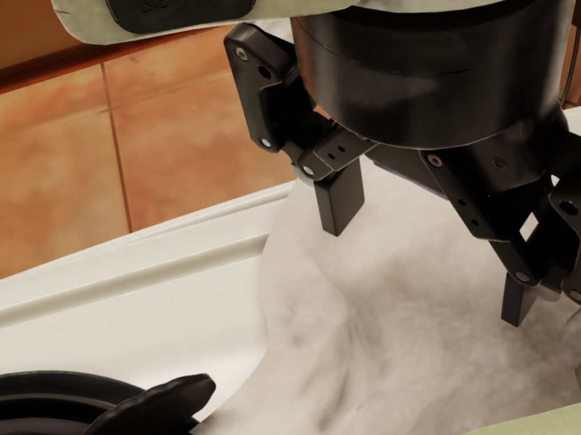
Prompt: Of the surface at (x=424, y=34) and the surface at (x=286, y=339), which lies nearer to the camera?
Response: The surface at (x=424, y=34)

Prompt: which one closer to camera, the surface at (x=241, y=347) or the utensil near (x=111, y=426)?
Response: The utensil near (x=111, y=426)

Prompt: From the camera, how far is the surface at (x=531, y=45), in inches? Round it.
Response: 8 in

Prompt: Estimate the real-world distance between the surface at (x=241, y=347) and the utensil near (x=111, y=426). Answer in inches. Round it.
Response: 3 in

Prompt: Is the surface at (x=431, y=42) less than 5 in from the camera? (yes/no)
Response: No

Prompt: Range to the surface at (x=312, y=19), in inches? Round it.
Response: 8 in

Prompt: If I'm looking through this camera, how far away is the surface at (x=312, y=54), in inches? Round it.
Response: 9 in

